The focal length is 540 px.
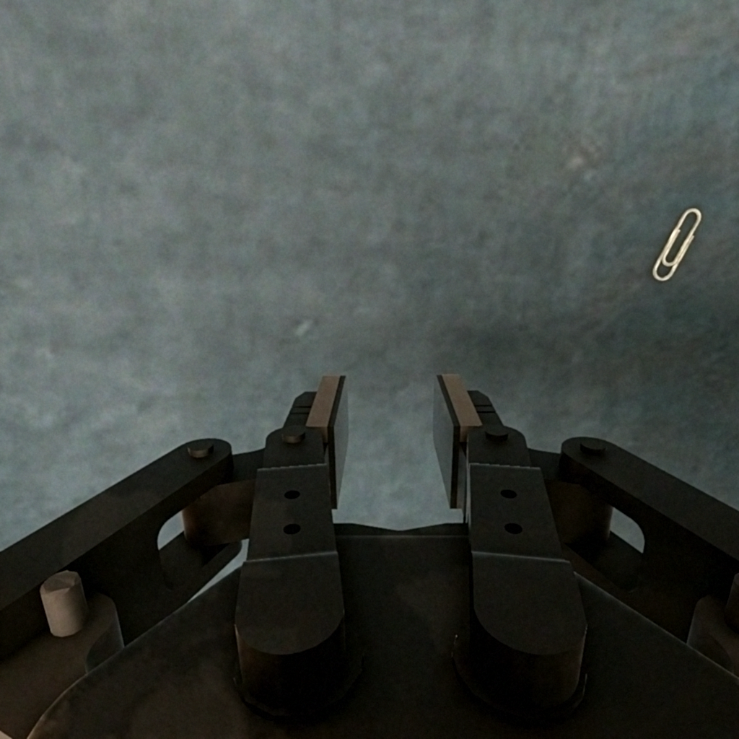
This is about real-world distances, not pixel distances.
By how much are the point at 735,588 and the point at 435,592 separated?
0.135 ft

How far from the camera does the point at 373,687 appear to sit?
0.199ft

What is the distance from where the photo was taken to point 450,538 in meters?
0.085

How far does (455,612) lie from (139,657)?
0.129 feet

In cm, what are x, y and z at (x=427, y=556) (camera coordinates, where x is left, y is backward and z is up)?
(-0.9, -8.1, -2.8)

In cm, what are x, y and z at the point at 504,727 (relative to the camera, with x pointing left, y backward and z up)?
(-1.4, -5.6, -3.7)

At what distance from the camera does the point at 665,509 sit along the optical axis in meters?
0.090

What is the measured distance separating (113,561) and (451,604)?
0.054 meters

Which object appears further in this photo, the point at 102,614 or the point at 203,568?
the point at 203,568

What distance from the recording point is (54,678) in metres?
0.070

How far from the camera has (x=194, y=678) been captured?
0.062m

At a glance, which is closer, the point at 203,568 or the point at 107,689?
the point at 107,689

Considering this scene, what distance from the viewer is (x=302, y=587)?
6.3cm

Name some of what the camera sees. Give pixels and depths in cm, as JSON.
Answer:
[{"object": "paper clip", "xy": [667, 246], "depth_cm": 21.0}]

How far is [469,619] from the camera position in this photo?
0.070 meters

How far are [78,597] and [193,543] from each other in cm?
3.7

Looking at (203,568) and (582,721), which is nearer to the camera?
(582,721)

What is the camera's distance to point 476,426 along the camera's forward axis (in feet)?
0.403
